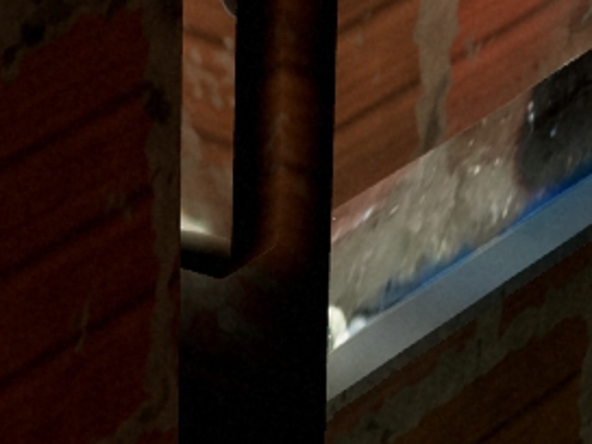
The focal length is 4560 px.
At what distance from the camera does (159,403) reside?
6.000ft

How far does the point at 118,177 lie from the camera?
5.761 ft

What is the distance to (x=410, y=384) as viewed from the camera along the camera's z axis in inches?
87.71

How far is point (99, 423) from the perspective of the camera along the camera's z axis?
1796 millimetres

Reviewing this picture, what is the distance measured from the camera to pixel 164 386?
182.7 cm

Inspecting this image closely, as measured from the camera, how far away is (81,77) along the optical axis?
67.54 inches

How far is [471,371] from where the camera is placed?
2.274 metres

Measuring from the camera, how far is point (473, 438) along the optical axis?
2297 millimetres

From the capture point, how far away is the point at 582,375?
93.42 inches
